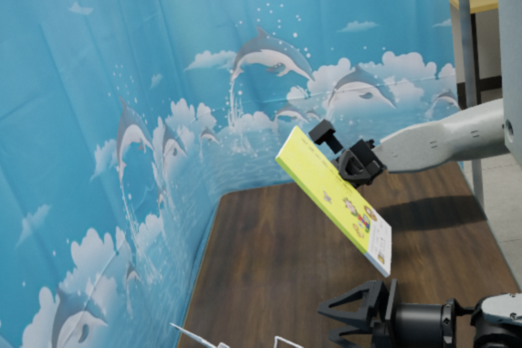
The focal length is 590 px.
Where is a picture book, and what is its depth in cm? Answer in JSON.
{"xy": [308, 170], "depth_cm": 89.4}
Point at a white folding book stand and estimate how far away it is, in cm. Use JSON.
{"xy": [222, 344], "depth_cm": 92.5}
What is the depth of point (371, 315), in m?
0.729
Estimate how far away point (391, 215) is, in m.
1.271
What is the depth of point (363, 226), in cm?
91.2
